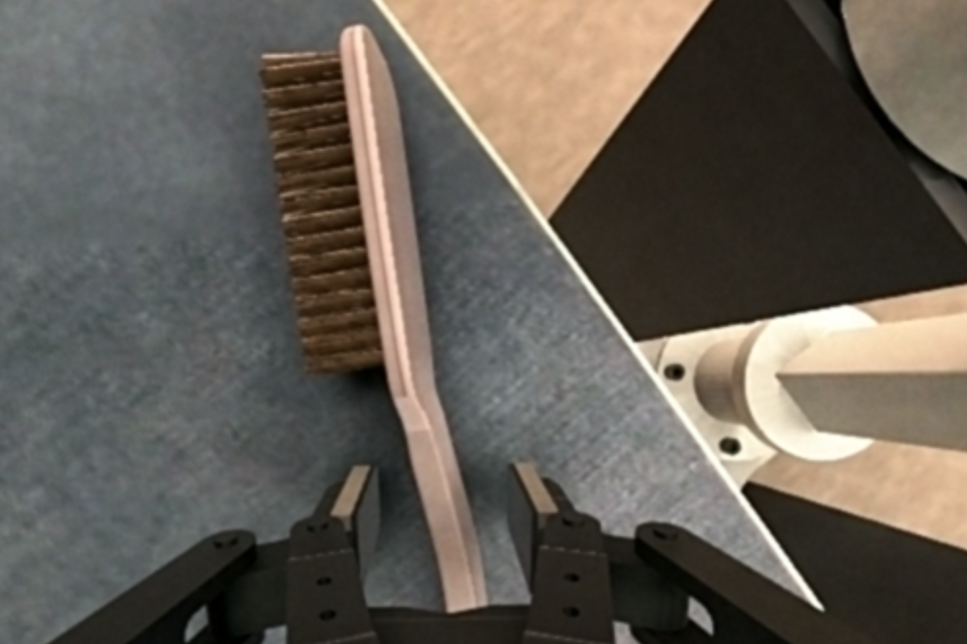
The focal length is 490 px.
Question: Would you say point <22, 388> is left or right of the gripper?
Answer: Left.

Question: Would you say point <948, 18> is left or right of the gripper?
Answer: Right.

Question: How far away does point <948, 18> sit from the point where this was shot? A rough figure will do.
Answer: Around 14 cm.

Question: Tell me the distance from the viewpoint to point <22, 388>. A rough figure will do.
Answer: Around 16 cm.

